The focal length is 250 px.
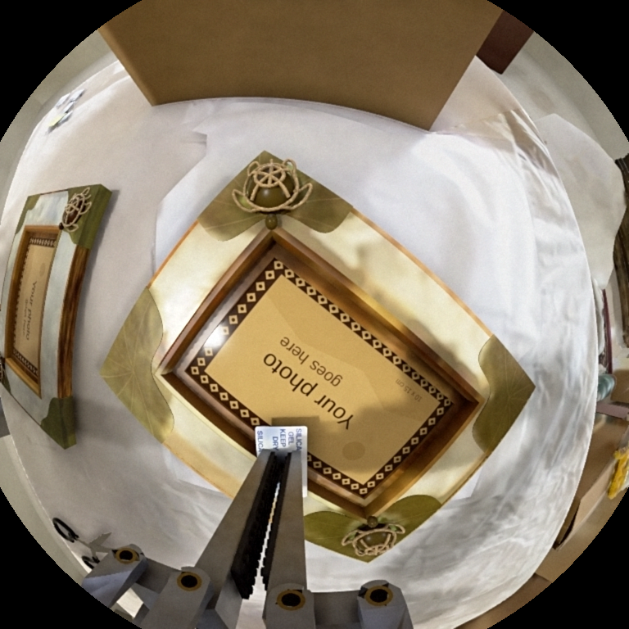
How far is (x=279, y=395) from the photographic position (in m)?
0.123

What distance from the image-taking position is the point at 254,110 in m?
0.143

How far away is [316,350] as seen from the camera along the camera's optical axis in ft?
0.405

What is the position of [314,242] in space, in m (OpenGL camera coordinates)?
(0.000, 0.034, -0.115)

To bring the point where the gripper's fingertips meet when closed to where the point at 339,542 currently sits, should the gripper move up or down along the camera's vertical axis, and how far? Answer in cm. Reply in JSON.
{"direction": "down", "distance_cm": 6.9}

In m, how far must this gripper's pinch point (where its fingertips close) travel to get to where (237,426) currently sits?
0.033

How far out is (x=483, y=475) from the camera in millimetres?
138

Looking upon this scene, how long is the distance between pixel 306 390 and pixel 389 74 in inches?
8.29

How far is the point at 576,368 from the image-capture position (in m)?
0.143

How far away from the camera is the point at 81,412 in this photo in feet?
0.431

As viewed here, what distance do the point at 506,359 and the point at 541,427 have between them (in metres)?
0.127

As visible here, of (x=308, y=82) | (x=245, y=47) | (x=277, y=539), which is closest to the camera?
(x=277, y=539)

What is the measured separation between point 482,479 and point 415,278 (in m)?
0.178

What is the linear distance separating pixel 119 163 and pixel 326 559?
385mm

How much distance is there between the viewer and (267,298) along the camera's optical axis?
0.124 metres

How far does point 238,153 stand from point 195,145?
0.047 metres

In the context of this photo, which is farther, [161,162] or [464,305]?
[161,162]

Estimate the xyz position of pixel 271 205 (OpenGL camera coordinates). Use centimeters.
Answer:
(-2.0, 5.2, -10.9)

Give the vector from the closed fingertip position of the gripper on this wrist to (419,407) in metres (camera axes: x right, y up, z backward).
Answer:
(0.075, 0.025, -0.017)

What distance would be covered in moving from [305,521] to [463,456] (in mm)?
102

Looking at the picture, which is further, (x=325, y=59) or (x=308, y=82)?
(x=308, y=82)

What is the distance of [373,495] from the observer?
0.119m

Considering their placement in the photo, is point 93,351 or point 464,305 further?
point 93,351

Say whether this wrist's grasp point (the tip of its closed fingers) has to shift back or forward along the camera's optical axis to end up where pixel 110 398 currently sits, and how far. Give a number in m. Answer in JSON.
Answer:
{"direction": "forward", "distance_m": 0.028}

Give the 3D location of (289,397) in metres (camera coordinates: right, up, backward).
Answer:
(-0.013, -0.043, -0.123)

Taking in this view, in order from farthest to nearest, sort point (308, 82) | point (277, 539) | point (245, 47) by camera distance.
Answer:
1. point (308, 82)
2. point (245, 47)
3. point (277, 539)

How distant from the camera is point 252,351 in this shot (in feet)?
0.405
